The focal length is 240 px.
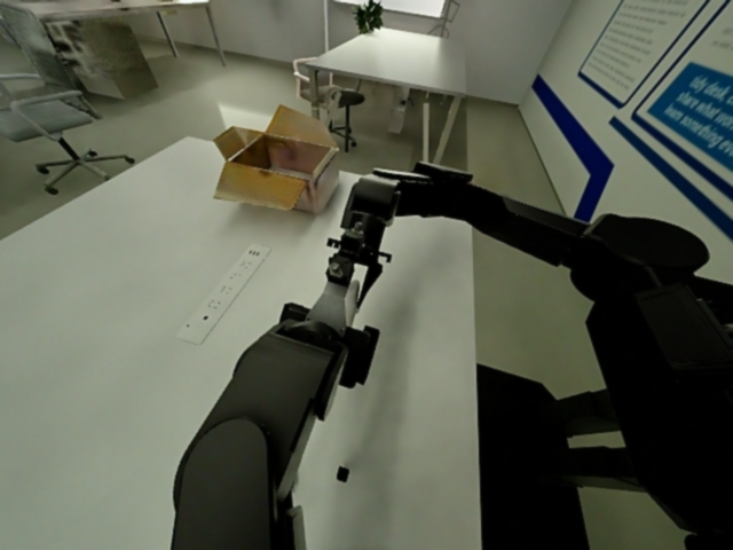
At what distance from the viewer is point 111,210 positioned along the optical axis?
70.7 centimetres

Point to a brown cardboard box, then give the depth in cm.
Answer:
(302, 152), 85.3 cm

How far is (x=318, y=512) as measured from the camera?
0.358m

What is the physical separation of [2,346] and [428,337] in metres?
0.844

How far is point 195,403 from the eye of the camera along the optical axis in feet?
1.406

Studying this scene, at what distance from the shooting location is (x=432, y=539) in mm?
352

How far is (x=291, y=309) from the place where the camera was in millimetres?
275

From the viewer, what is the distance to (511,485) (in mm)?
785

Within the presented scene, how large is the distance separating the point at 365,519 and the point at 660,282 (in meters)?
0.514

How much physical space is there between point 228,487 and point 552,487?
1131mm

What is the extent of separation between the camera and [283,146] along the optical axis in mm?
850

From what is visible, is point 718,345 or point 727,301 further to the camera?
point 727,301

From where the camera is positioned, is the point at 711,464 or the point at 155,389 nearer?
the point at 711,464

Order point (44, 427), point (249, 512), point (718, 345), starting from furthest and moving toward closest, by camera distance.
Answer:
point (44, 427) > point (718, 345) > point (249, 512)

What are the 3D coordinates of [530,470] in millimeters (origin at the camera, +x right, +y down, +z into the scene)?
(391, 465, 569)

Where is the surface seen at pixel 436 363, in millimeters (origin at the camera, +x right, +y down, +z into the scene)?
(151, 190, 512)

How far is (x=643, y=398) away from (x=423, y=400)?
30.0 centimetres

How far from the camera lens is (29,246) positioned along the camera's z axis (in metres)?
0.602
